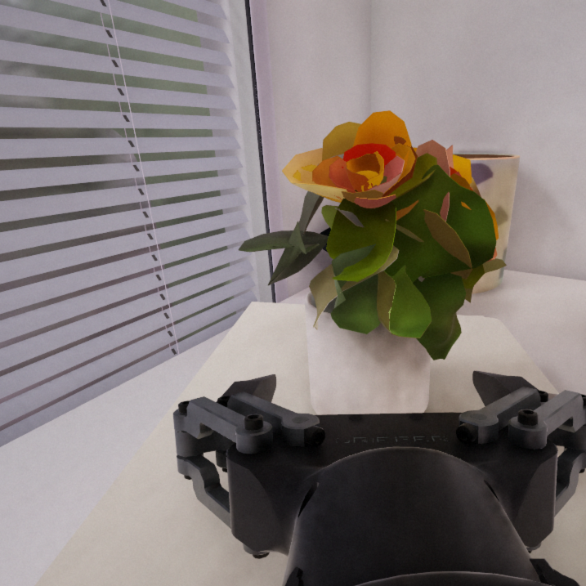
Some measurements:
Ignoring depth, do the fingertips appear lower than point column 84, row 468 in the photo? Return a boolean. False
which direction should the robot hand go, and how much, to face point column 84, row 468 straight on 20.8 cm to the left; 9.1 cm down
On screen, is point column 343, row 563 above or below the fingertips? Below
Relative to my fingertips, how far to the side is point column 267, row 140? 12.1 cm to the left
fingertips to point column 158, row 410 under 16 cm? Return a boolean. False
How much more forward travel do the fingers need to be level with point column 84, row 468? 6.0 cm
